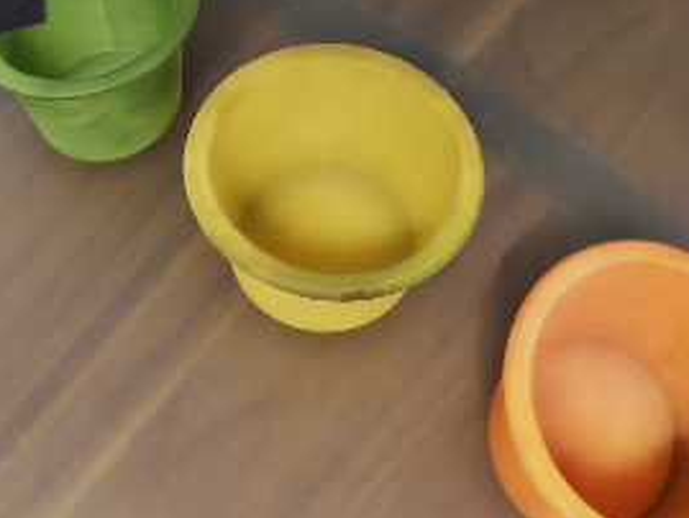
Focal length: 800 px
Query: Looking at this photo, what's the depth of the spot at pixel (495, 509)?
Result: Maybe 16.0 centimeters.
Query: If you measured straight from the yellow stacking cup seen at (303, 175) to the orange stacking cup seen at (608, 357) with a ruler, what would you get?
Result: Close to 8.2 centimeters.
Query: what is distance of the green stacking cup seen at (144, 6) to the camera
Result: It's about 18.4 centimeters away.
Query: The orange stacking cup seen at (608, 357) — depth?
Result: Its depth is about 17.5 centimeters.
Query: The spot at pixel (370, 483) or the yellow stacking cup seen at (303, 175), farther from camera?
Result: The yellow stacking cup seen at (303, 175), it's more distant.
Query: The spot at pixel (610, 157) or the spot at pixel (96, 314): which one is farther away from the camera?
Result: The spot at pixel (610, 157), by depth.
